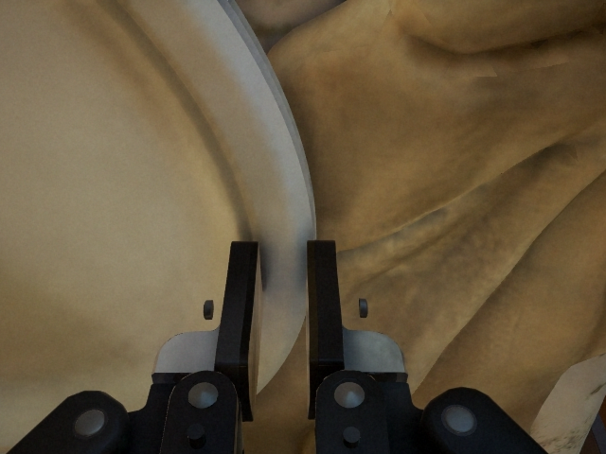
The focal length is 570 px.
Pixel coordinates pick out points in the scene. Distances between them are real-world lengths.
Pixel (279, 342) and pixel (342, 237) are 4 cm apart.
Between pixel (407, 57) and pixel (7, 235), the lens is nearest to pixel (407, 57).
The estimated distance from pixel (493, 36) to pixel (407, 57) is 2 cm.
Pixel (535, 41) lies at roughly 13 cm from the camera.
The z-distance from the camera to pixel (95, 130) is 14 cm.
